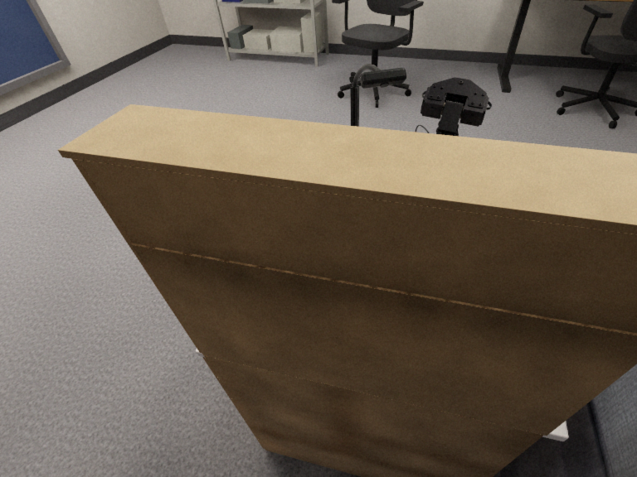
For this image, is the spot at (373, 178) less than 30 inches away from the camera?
yes
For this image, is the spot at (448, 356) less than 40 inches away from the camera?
yes
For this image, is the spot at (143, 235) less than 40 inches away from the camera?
yes
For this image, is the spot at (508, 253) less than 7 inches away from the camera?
no
